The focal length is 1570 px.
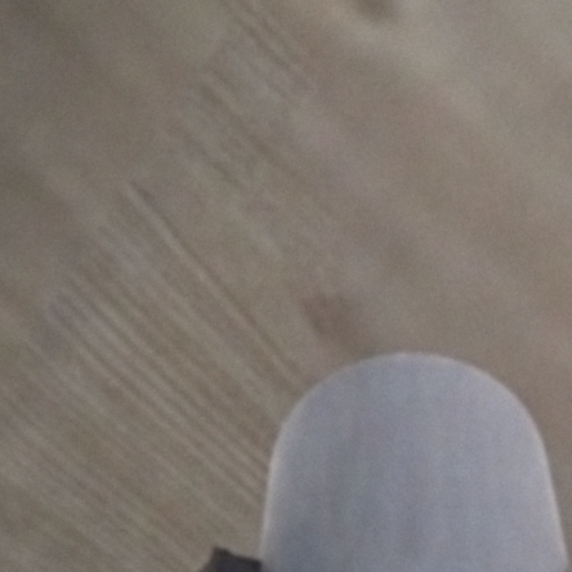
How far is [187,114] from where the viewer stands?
325mm

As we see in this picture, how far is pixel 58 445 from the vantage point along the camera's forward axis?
353 mm

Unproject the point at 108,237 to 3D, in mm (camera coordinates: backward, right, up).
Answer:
(-335, -37, 10)

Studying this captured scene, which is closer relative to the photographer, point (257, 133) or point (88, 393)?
point (257, 133)

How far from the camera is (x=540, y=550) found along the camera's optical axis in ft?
0.45

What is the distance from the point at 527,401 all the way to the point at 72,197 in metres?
0.11

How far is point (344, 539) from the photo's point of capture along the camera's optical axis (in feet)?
0.44

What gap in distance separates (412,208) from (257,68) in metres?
0.04

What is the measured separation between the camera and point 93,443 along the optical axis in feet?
1.16

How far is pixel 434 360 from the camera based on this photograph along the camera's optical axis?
0.17 m

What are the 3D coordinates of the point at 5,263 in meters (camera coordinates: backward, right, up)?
(-0.338, -0.059, 0.005)

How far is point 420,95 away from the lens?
32.4cm

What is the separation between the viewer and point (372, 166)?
0.33 meters

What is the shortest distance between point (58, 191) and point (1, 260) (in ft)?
0.07

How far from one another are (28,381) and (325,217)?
75 mm

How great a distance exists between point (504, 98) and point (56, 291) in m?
0.10

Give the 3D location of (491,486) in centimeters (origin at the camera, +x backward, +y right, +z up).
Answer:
(-14.3, 1.9, -1.8)

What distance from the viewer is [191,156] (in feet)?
1.08

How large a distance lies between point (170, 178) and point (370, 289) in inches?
1.91
